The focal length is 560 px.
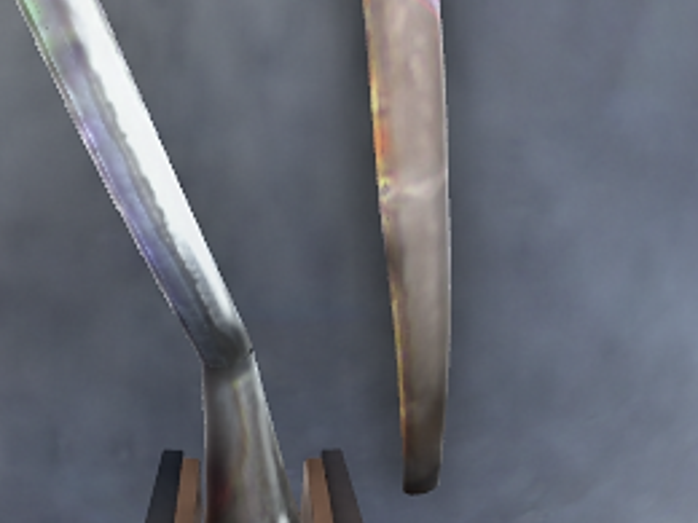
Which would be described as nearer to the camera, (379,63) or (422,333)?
(379,63)

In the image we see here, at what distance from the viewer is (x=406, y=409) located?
0.135 meters

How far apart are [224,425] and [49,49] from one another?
0.200 ft

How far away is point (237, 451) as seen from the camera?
0.280 ft

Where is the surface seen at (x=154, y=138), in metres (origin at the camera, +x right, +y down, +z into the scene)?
(-0.023, -0.015, 0.063)

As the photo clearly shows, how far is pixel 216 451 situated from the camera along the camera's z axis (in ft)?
0.283

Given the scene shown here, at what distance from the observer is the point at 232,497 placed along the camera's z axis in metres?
0.087

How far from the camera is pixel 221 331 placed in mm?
78

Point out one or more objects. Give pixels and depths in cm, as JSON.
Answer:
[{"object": "long flat metal bar", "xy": [425, 341], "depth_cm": 12.5}]

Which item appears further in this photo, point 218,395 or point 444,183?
point 444,183

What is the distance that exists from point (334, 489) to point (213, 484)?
0.021m

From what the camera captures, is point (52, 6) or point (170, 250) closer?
point (52, 6)

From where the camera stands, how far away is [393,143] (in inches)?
4.15

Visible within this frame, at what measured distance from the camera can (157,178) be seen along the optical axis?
0.064 metres

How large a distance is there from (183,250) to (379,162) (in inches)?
2.01

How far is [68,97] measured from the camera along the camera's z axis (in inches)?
2.18

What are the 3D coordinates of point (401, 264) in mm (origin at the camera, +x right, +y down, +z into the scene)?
(11, 1, 116)

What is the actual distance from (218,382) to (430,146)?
59mm
